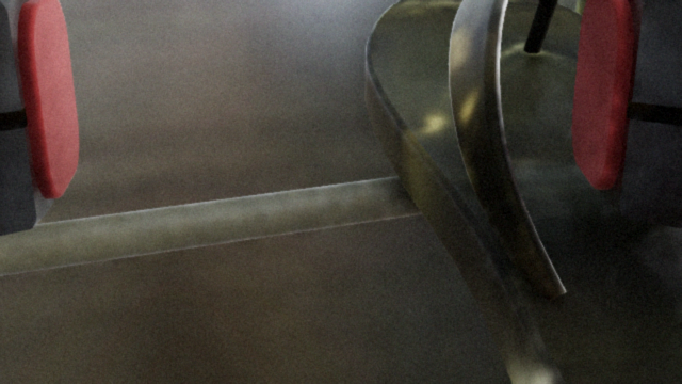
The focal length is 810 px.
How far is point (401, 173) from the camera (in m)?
0.225
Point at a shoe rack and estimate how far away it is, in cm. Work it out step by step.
Pixel: (283, 212)
Opposite edges: (204, 201), (211, 245)
Apparent span = sqrt((211 - 204)**2 + (245 - 201)**2) = 45 px
True span ~ 1.2 cm
Distance from the camera = focal length * true span / apparent span = 810 * 1.2 / 45 = 21.6 cm
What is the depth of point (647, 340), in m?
0.138
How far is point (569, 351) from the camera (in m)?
0.136
